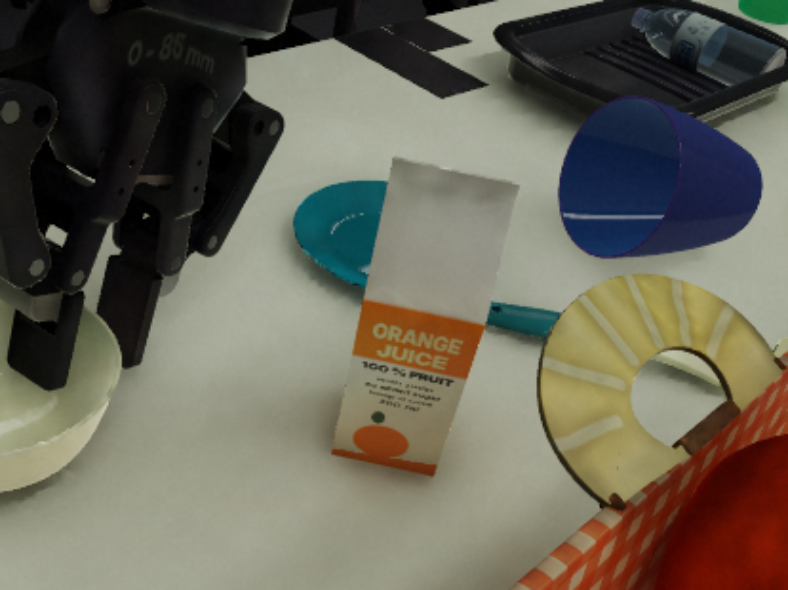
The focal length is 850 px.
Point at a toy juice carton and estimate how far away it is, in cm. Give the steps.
Pixel: (400, 398)
Edges: (361, 305), (483, 331)
Apparent span = sqrt((483 - 361)^2 + (331 - 305)^2) = 125 px
Physical span ≈ 3.8 cm
Distance from the camera = focal length * physical span / apparent span = 850 * 3.8 / 125 = 25.8 cm
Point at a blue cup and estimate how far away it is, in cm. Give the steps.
Pixel: (644, 195)
Edges: (565, 154), (743, 226)
Apparent span = sqrt((743 - 565)^2 + (226 - 154)^2) = 192 px
Physical span ≈ 9.7 cm
Distance from the camera = focal length * physical span / apparent span = 850 * 9.7 / 192 = 42.9 cm
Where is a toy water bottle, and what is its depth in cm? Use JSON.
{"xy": [697, 40], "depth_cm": 62.7}
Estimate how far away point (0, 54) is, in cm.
21.8
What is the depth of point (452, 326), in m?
0.263
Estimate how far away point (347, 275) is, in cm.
38.2
